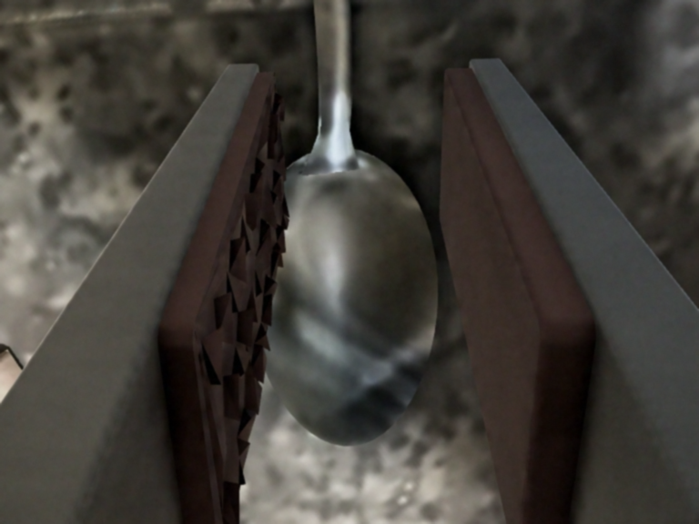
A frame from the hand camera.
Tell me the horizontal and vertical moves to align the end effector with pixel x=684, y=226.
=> right: 4.8 cm, down: 1.8 cm
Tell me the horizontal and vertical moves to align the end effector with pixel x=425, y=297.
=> right: 0.9 cm, down: 2.6 cm
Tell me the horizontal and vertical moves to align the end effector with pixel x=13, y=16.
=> left: 4.9 cm, up: 1.1 cm
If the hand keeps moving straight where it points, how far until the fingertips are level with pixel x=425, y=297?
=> 0.9 cm
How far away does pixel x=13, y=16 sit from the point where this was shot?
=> 11.1 cm
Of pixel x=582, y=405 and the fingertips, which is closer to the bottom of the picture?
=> pixel x=582, y=405
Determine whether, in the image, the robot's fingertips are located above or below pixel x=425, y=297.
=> above
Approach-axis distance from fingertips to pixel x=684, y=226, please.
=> 1.6 cm
